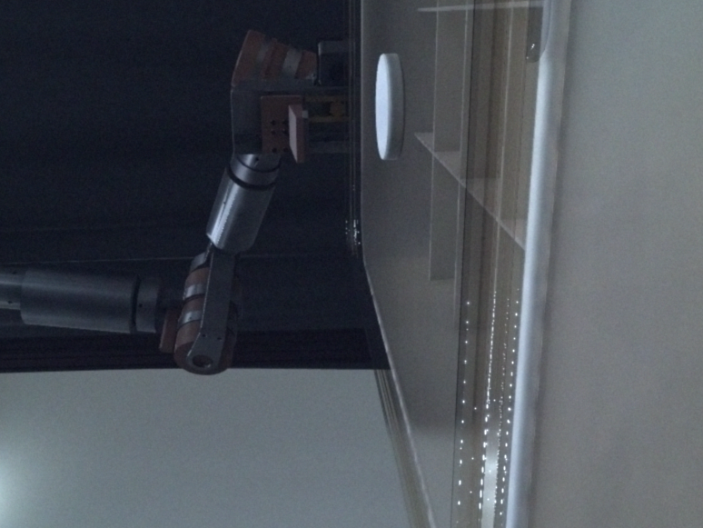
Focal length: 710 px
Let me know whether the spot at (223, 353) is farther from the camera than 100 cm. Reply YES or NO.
NO

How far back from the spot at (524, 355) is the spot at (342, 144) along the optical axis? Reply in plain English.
By about 38.4 cm.

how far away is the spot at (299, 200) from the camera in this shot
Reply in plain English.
177.4 cm from the camera.

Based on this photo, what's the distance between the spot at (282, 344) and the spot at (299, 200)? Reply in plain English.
It comes to 36.5 cm.

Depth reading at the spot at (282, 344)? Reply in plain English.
About 167.3 cm.

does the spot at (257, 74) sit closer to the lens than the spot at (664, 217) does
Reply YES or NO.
NO

